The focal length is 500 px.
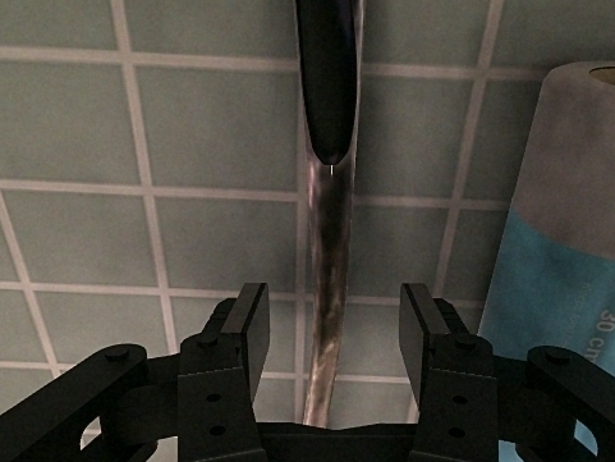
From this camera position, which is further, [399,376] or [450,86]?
[399,376]

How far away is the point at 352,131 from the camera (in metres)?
0.126

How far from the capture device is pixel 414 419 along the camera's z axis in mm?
205

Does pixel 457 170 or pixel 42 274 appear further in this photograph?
pixel 42 274

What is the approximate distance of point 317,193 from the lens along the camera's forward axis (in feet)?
0.433

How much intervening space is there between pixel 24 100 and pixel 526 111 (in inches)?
5.50

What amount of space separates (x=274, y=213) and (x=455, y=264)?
0.063m

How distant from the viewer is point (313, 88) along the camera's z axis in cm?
11.9

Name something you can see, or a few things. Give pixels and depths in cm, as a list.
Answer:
- silver ladle [334, 145]: 12.5 cm

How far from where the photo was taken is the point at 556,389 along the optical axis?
9.7 centimetres

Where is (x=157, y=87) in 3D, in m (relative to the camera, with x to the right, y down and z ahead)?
(-0.041, -0.039, 0.141)

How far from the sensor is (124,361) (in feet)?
0.352

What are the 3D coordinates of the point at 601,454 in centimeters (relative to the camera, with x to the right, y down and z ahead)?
(5.2, 4.0, 8.7)

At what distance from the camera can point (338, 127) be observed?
0.123 meters

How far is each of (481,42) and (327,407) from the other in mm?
125

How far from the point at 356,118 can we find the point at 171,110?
5.3 centimetres

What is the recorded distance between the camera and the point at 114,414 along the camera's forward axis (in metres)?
0.107

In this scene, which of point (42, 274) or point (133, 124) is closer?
point (133, 124)
